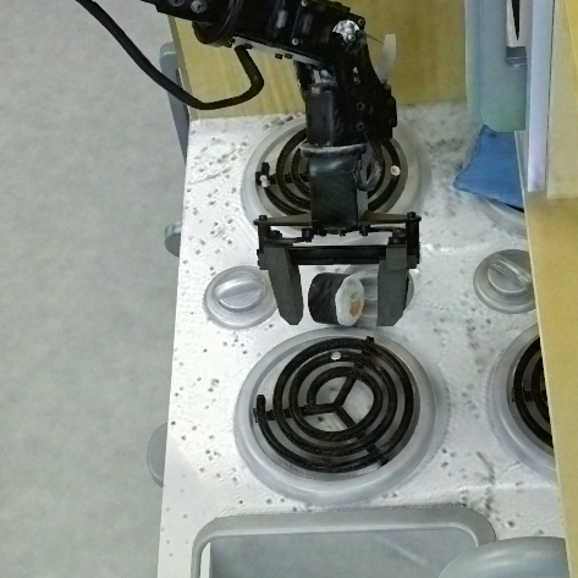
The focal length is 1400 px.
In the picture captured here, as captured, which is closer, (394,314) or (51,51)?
(394,314)

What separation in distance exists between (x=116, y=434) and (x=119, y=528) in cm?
12.6

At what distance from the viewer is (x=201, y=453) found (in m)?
0.920

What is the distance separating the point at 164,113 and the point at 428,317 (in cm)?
108.3

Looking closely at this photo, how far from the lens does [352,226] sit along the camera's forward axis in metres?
0.831

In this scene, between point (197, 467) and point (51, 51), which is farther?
point (51, 51)

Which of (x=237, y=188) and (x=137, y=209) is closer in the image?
(x=237, y=188)

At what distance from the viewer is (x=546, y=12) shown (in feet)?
2.036

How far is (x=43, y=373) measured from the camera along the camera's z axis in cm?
172.6

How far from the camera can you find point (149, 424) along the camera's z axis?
166.3cm

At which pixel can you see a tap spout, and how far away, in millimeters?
(502, 565), 642 millimeters

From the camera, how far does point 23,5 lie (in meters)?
2.158

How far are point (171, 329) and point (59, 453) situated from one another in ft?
0.701

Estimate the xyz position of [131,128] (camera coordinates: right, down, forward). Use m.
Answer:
(-0.222, -0.225, 1.968)

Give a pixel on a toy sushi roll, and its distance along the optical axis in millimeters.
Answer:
[339,299], 938 millimeters

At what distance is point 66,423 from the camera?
1677 mm

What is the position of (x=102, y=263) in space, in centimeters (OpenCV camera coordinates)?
(-24.4, -3.3, 182.4)

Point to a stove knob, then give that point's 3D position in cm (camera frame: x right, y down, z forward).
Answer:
[236, 293], at (-3.7, 0.3, 98.2)

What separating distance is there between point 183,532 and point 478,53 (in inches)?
14.95

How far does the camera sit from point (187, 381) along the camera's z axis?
0.956m
